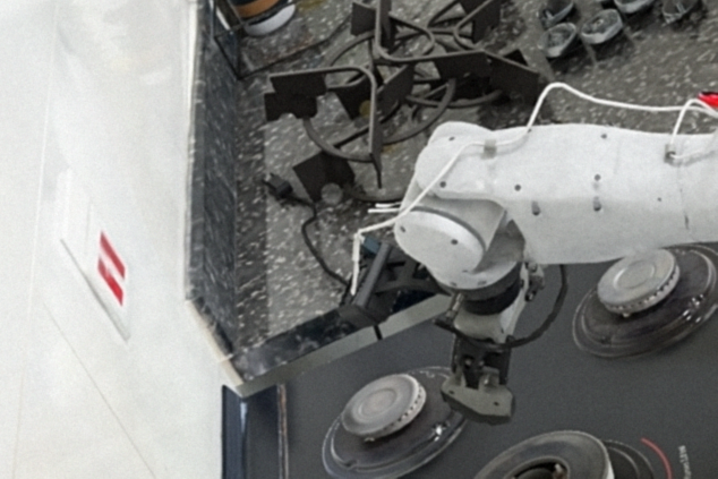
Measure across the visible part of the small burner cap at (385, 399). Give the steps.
Real span ≈ 7.5 cm
Endpoints: (345, 427), (415, 380)
Span in the image = sqrt((415 - 345)^2 + (427 - 380)^2) = 84 px
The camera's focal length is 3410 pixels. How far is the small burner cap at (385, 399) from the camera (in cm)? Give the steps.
Distance from the camera = focal length * real span / span in the image = 3410 * 7.5 / 84 = 304.5 cm
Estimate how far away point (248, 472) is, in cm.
310.9
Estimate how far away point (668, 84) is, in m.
3.268
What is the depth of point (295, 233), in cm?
337.7
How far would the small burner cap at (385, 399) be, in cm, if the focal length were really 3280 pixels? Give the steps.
Distance from the camera = focal length * real span / span in the image = 3280 * 7.5 / 84 = 292.9 cm
